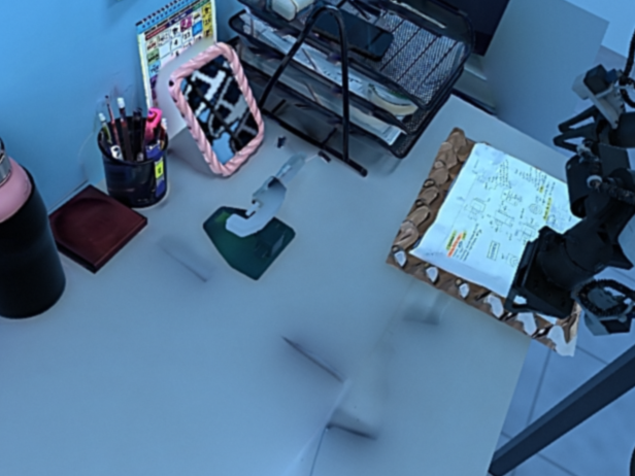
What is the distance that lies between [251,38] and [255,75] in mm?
88

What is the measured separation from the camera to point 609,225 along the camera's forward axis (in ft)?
1.77

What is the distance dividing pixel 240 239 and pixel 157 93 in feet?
0.81

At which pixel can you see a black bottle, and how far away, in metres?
(7, 231), 0.613 metres

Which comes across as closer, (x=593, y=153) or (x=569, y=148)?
(x=593, y=153)

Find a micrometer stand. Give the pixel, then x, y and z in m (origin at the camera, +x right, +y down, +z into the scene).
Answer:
(242, 229), at (-0.098, -0.012, 0.793)

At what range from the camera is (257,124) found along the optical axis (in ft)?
3.20

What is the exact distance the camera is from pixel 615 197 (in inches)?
20.03

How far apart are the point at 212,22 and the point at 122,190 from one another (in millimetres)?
293

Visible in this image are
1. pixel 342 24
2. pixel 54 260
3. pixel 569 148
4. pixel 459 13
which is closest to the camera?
pixel 54 260

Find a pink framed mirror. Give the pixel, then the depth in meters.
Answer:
(222, 105), 0.909 meters

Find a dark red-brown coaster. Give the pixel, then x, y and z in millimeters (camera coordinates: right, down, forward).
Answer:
(93, 237), at (-294, -2, 813)

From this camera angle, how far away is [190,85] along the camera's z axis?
85.5 centimetres

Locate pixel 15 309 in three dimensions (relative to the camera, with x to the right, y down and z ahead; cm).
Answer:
(-34.6, 8.2, 72.3)

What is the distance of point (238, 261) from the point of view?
83.1 cm

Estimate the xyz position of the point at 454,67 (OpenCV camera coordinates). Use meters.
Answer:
(0.227, -0.284, 0.956)

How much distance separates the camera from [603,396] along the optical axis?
3.503 ft

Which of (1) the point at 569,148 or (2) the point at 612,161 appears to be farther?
(1) the point at 569,148

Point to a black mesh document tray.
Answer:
(399, 73)

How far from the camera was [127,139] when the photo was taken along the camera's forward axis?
84.9 centimetres

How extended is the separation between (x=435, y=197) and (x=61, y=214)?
552mm

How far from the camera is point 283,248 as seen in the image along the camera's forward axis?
2.862 ft
